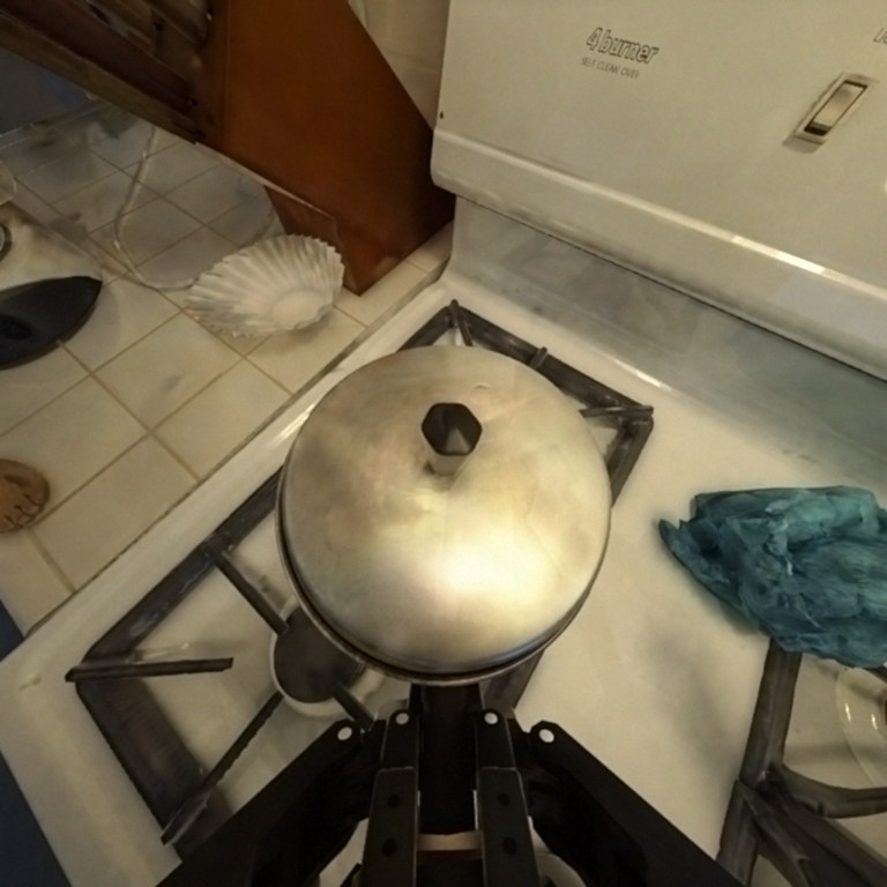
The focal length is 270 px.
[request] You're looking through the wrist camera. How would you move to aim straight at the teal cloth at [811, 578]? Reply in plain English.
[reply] Pointing the fingers straight at the teal cloth calls for a shift of 0.224m to the right and 0.041m up.
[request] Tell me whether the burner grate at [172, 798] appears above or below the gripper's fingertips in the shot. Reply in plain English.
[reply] The burner grate at [172, 798] appears below the gripper's fingertips in the shot.
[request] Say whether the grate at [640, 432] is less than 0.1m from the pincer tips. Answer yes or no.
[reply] No
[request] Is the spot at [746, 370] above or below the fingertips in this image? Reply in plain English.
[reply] In the image, the spot at [746, 370] is above the fingertips.
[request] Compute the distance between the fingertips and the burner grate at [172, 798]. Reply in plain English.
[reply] Straight-line range from the fingertips to the burner grate at [172, 798]: 0.197m.
